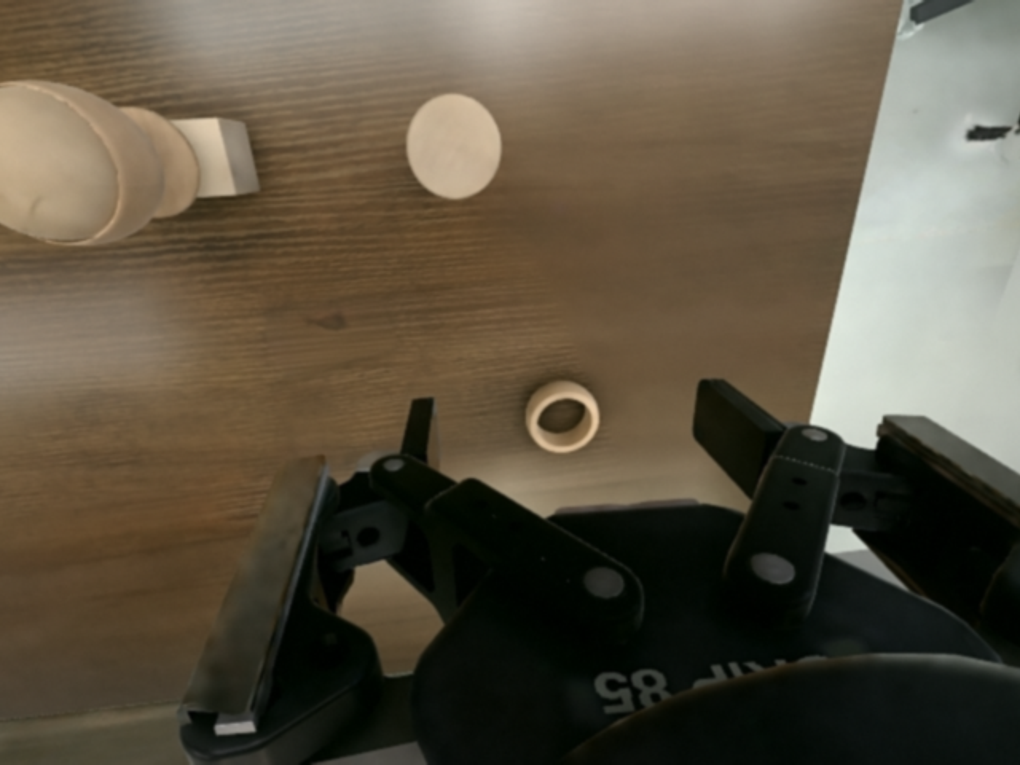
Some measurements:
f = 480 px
### Pick the farther one: the wooden arch block or the wooden ring.
The wooden ring

### Pick the farther one: the wooden cylinder or the wooden egg cup at x=168, y=163.
The wooden egg cup

### Compute the norm of the vector from the wooden cylinder at x=462, y=137 to the wooden ring at x=588, y=431. Roughly is fine.
18 cm

### Across, is the wooden ring bigger than 9 cm?
No

### How wide is the wooden cylinder from the gripper's point of view? Roughly is fine.
3 cm

